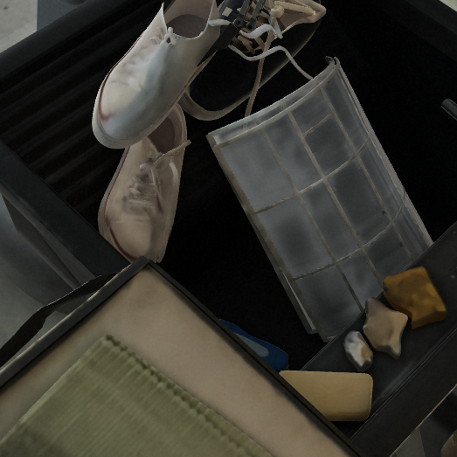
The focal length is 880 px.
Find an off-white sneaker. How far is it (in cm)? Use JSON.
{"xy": [174, 50], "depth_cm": 91.7}
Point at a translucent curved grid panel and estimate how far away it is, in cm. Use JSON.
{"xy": [318, 225], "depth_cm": 107.5}
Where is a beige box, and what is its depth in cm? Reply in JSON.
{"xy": [309, 454], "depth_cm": 62.8}
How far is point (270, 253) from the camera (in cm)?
110.8
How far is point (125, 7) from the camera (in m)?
1.079
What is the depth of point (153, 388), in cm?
64.9
